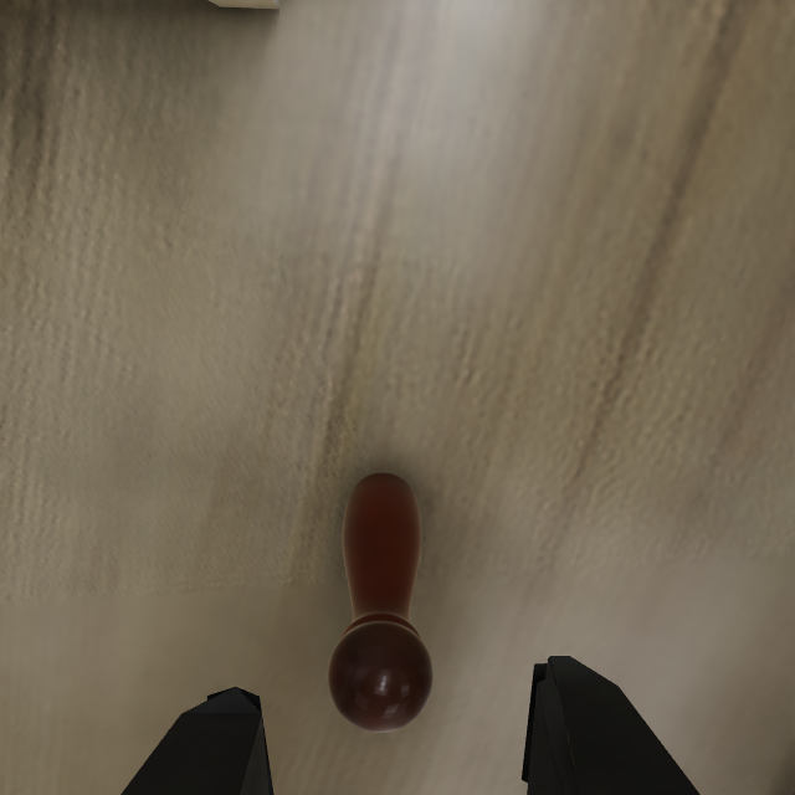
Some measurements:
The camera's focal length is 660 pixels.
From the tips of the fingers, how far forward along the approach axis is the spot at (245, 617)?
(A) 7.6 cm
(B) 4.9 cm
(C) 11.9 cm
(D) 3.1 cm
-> A
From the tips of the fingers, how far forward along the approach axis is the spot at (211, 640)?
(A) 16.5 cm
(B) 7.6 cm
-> B
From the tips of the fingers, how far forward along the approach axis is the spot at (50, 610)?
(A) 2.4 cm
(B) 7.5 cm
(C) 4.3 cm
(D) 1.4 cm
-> B
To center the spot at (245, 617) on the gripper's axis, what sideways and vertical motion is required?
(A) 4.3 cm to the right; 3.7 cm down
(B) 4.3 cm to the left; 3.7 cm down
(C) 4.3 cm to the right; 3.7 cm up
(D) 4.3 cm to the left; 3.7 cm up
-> B
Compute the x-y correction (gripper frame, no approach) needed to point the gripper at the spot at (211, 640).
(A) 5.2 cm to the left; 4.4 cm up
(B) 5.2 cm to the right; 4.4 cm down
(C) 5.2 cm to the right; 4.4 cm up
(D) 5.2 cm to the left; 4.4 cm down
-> D
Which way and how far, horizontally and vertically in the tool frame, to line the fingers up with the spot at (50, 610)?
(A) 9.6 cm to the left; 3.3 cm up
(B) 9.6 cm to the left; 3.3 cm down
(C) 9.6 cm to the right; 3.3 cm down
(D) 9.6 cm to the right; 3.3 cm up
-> B
